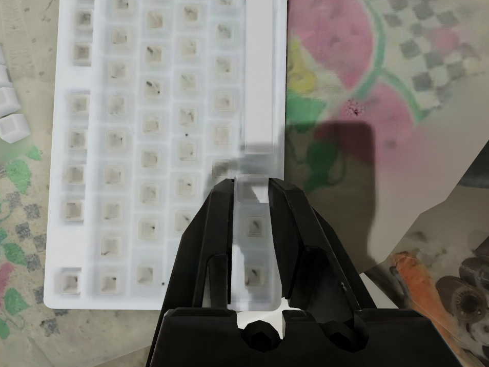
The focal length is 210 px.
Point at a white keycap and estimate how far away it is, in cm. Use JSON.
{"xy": [258, 182], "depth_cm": 10.3}
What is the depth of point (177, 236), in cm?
11.7
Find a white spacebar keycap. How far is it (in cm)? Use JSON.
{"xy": [258, 139], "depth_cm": 11.5}
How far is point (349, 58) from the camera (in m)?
0.125
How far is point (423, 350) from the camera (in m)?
0.023
